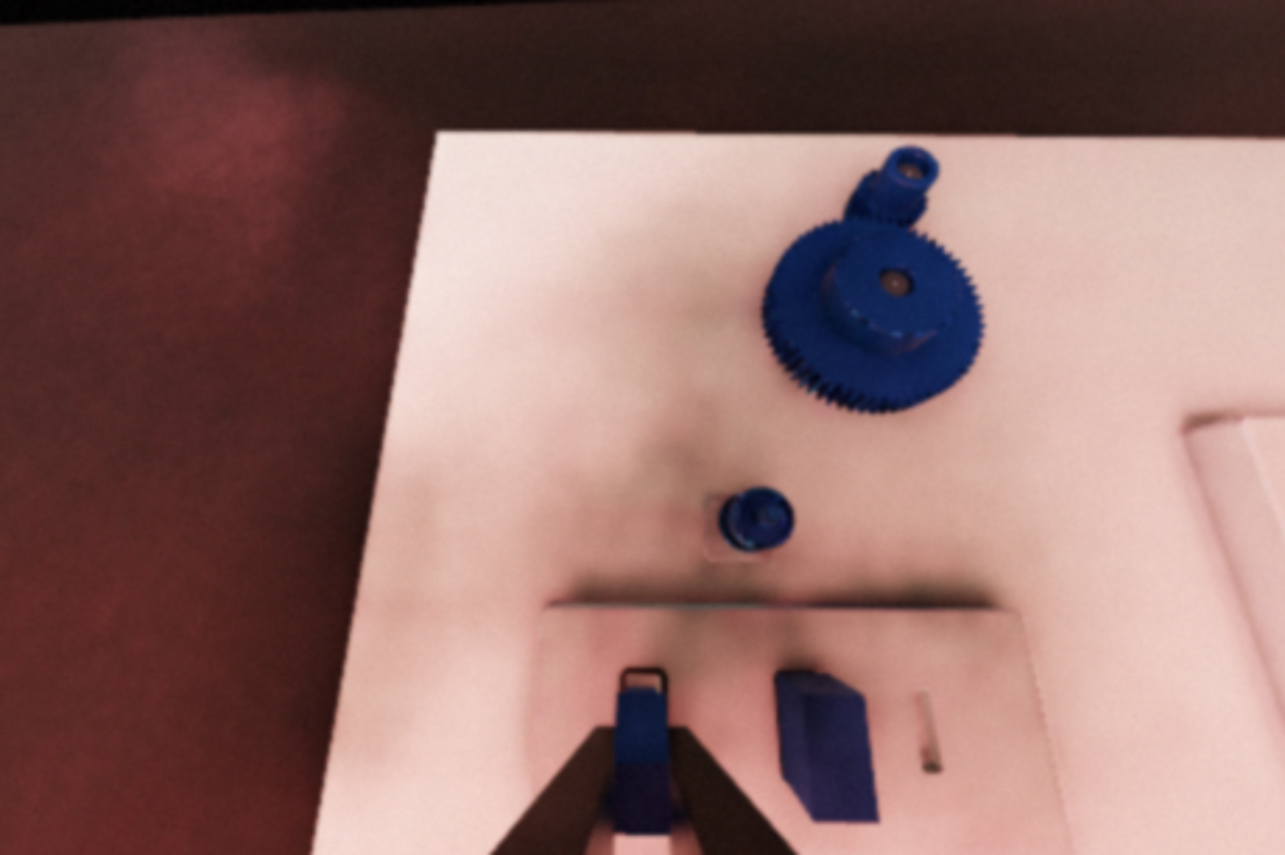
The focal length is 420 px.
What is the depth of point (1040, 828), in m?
0.09
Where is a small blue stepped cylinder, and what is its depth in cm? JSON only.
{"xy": [769, 512], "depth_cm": 8.4}
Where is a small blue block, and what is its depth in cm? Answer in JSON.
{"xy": [638, 817], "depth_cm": 6.6}
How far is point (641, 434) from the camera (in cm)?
12.3
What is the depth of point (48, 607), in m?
0.12
